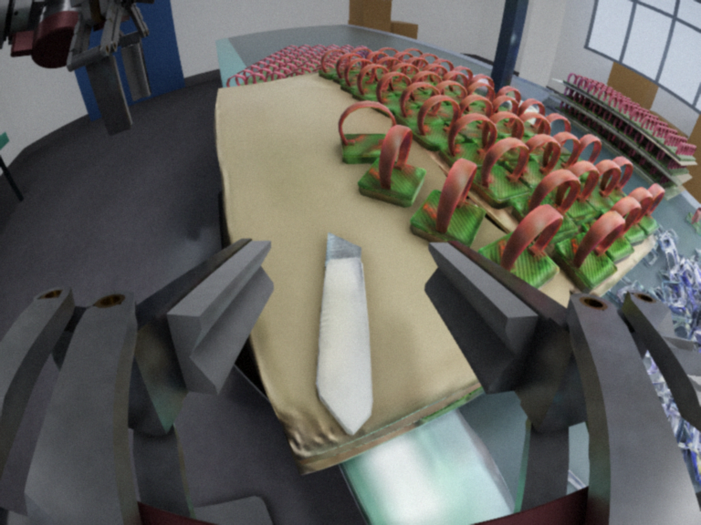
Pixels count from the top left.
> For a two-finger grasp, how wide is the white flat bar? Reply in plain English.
It measures about 2.3 cm.
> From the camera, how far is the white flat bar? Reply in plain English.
Its depth is about 13.1 cm.
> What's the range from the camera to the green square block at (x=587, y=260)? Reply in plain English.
Looks like 17.1 cm.
